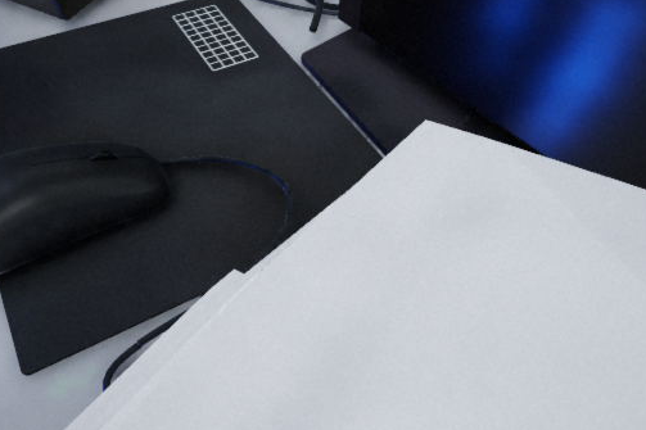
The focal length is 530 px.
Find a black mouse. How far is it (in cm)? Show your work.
Position in the image: (13, 194)
Endpoints: (14, 151), (55, 248)
Size in the image = √((55 − 14)² + (248 − 151)²) = 105 px
Actual size ≈ 5.1 cm
Depth = focal length × actual size ÷ size in the image = 530 × 5.1 ÷ 105 = 25.7 cm
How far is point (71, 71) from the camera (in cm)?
34.9
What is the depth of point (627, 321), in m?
0.14
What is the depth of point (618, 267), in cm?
15.4
